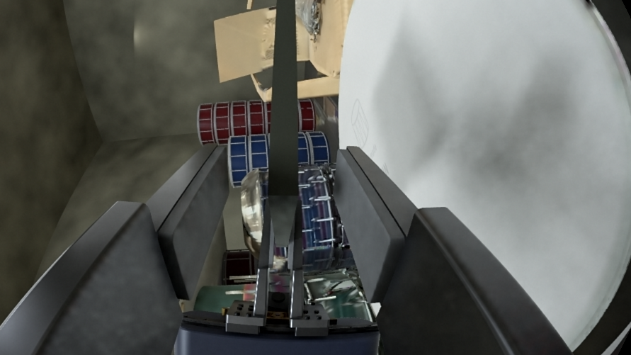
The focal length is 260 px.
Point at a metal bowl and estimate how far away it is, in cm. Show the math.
Pixel: (248, 198)
Endpoints: (248, 172), (254, 257)
Apparent size = √((254 − 248)² + (257 − 172)²) = 85 px
True size ≈ 35.0 cm
Depth = focal length × true size / apparent size = 260 × 35.0 / 85 = 107.1 cm
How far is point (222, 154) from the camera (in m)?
0.079
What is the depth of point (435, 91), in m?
0.201
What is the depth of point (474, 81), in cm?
14.7
